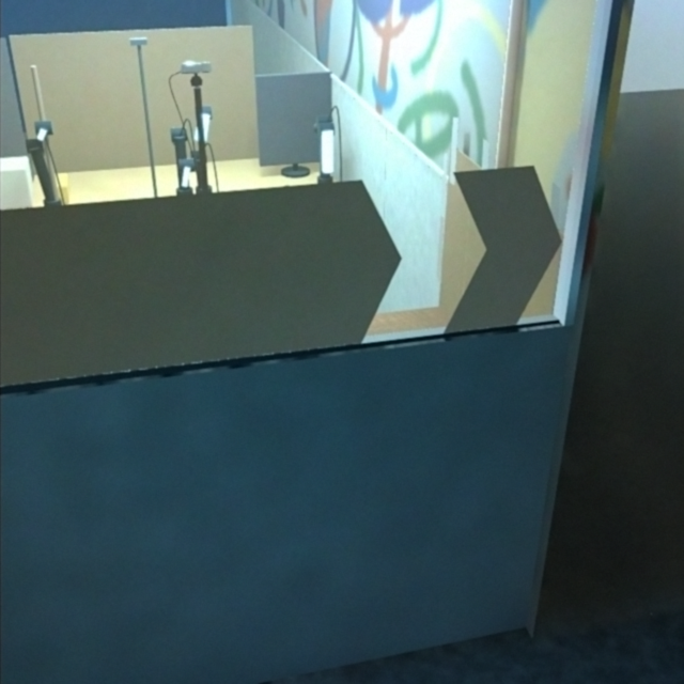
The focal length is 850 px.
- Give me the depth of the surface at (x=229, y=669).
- about 2.50 m
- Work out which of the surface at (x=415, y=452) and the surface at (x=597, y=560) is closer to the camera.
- the surface at (x=415, y=452)
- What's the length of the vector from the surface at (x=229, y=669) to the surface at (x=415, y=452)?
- about 0.88 m
